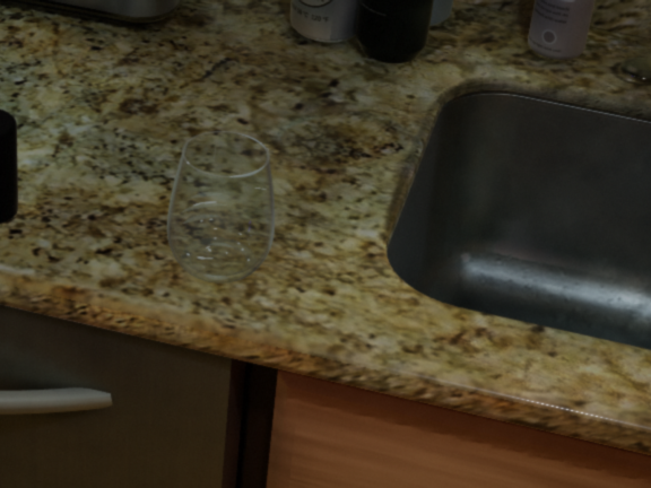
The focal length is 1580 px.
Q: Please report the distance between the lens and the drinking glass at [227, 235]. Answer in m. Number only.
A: 1.19
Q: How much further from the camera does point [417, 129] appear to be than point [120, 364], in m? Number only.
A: 0.22
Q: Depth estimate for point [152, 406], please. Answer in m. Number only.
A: 1.26
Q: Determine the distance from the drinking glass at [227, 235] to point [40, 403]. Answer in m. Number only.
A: 0.22
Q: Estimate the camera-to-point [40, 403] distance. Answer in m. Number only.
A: 1.26
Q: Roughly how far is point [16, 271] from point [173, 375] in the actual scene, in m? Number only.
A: 0.15
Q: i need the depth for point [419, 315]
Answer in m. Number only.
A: 1.23
